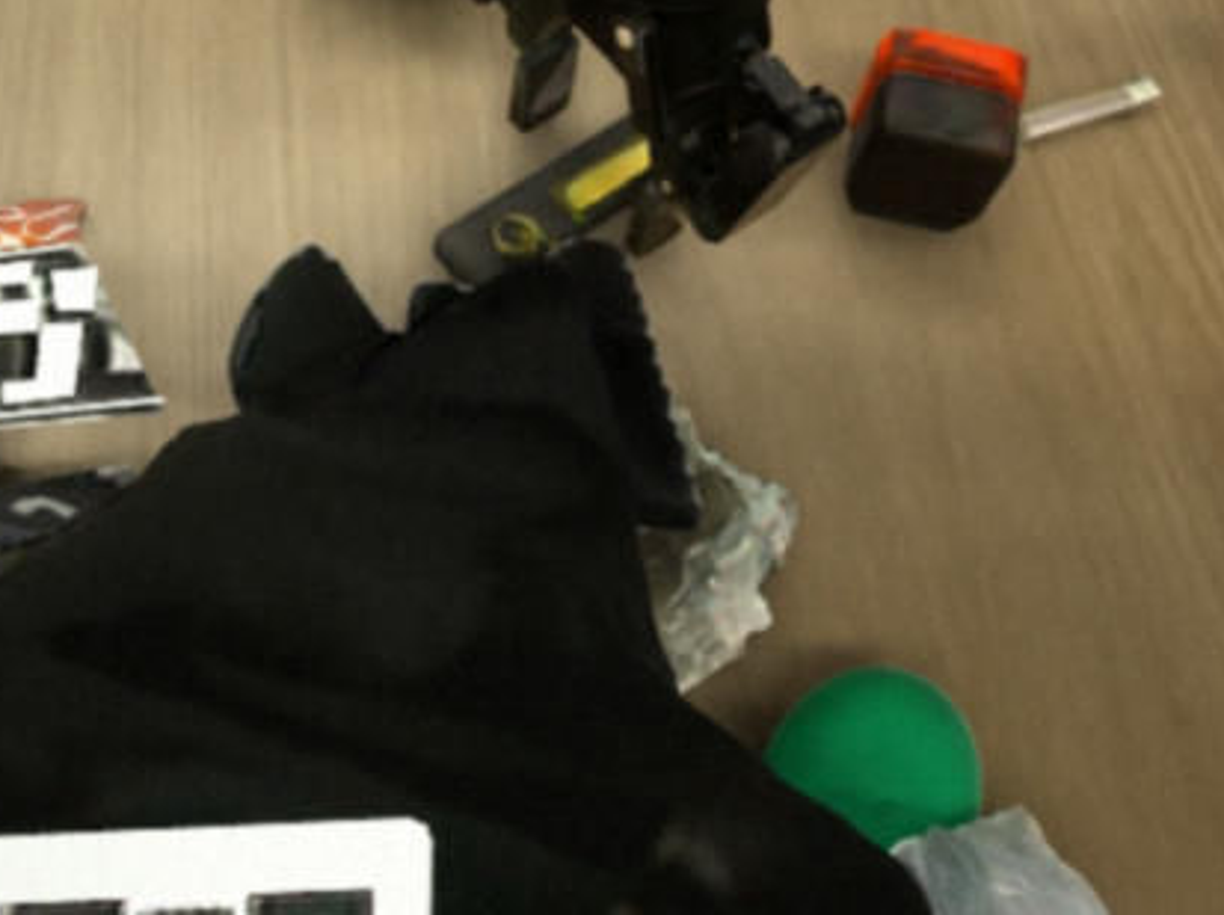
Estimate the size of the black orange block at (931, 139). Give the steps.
True span ≈ 6.3 cm
Endpoints: (912, 225), (955, 35)
Span in pixels = sqrt((955 - 912)^2 + (225 - 35)^2) = 195 px
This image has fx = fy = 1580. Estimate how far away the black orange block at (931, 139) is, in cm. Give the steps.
Depth = focal length * true span / span in pixels = 1580 * 6.3 / 195 = 51.0 cm
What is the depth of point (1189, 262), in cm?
54.5
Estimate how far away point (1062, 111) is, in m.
0.562
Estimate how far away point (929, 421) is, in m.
0.503
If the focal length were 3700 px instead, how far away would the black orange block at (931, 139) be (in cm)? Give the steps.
Depth = focal length * true span / span in pixels = 3700 * 6.3 / 195 = 119.5 cm
